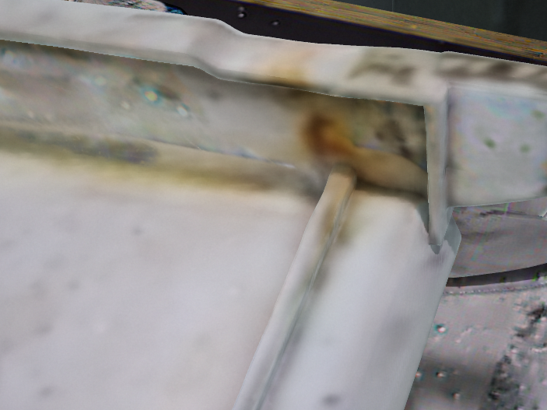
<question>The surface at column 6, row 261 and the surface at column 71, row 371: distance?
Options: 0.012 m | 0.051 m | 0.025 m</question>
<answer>0.051 m</answer>
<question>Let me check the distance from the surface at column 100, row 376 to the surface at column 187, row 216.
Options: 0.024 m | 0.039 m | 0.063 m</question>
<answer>0.063 m</answer>
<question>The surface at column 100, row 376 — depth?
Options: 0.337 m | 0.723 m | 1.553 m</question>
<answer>0.337 m</answer>
